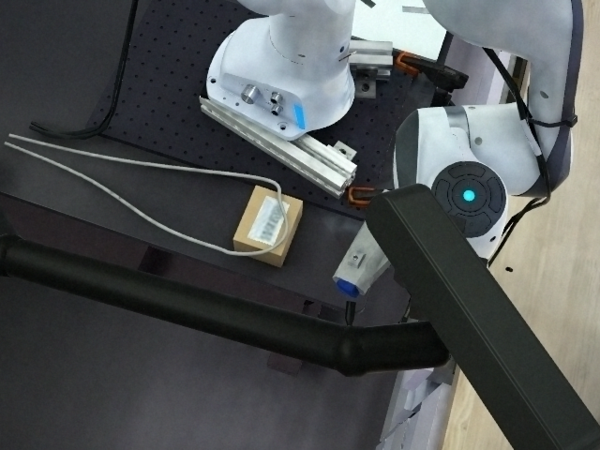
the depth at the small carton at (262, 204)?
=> 108.5 centimeters
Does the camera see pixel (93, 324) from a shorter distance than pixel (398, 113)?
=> nope
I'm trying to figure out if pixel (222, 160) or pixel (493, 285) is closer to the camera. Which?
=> pixel (493, 285)
